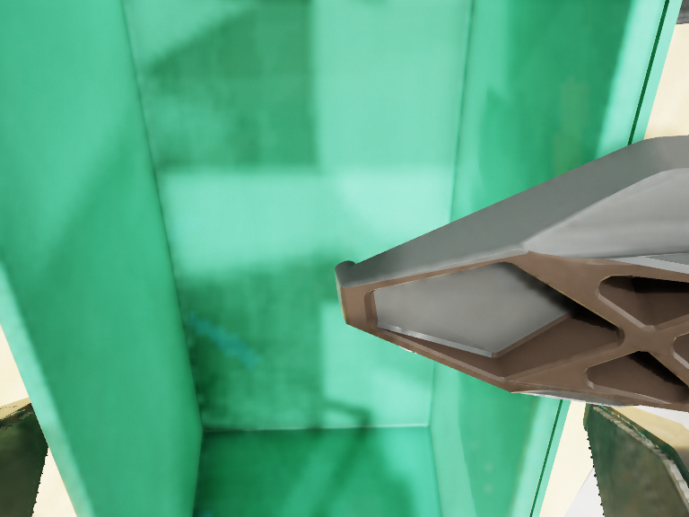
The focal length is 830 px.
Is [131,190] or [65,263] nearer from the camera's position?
[65,263]

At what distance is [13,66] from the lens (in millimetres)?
85

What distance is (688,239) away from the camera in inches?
2.80

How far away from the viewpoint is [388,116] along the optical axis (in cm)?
14.8

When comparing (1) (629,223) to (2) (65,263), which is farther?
(2) (65,263)

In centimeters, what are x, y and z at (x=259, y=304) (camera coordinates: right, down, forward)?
(-1.8, 1.0, 17.8)

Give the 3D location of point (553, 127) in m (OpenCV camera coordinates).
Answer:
(0.022, -0.014, 0.089)

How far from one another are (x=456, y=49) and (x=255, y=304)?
0.231 ft

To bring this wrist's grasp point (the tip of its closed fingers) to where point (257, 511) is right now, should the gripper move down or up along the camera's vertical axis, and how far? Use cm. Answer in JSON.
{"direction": "down", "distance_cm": 3.5}

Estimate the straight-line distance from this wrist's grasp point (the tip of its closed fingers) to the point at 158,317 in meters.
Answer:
0.040

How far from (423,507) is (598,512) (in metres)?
0.734

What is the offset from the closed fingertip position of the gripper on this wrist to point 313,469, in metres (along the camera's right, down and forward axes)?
(-0.004, 0.027, 0.064)

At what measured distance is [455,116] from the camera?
149mm

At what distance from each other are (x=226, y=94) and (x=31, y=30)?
5.5cm

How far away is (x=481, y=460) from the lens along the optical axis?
13.6cm

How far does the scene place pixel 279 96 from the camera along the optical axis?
0.145 meters

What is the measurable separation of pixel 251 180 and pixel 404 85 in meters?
0.034

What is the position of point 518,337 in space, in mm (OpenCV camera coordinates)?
(18, 8, 84)

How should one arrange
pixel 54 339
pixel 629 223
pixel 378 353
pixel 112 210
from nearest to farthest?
pixel 629 223
pixel 54 339
pixel 112 210
pixel 378 353

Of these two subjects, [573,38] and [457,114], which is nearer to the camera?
[573,38]

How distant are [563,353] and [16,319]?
56mm

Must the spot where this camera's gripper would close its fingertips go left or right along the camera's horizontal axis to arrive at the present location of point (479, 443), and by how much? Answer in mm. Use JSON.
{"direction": "right", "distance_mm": 26}

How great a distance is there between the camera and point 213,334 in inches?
7.24

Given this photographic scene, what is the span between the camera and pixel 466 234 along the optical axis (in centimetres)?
7.6

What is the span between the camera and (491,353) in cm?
8.5

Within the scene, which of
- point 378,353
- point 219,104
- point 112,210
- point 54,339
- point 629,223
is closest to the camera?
point 629,223

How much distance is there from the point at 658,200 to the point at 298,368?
0.132 m
